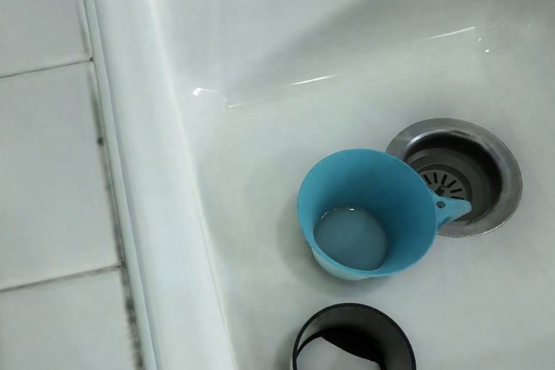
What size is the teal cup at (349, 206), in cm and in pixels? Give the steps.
Real span: about 9.8 cm
Edges: (303, 179), (426, 253)
Span in the image = sqrt((426 - 303)^2 + (253 - 179)^2) = 144 px
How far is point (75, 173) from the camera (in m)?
0.25
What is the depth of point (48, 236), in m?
0.24
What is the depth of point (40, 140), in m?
0.26
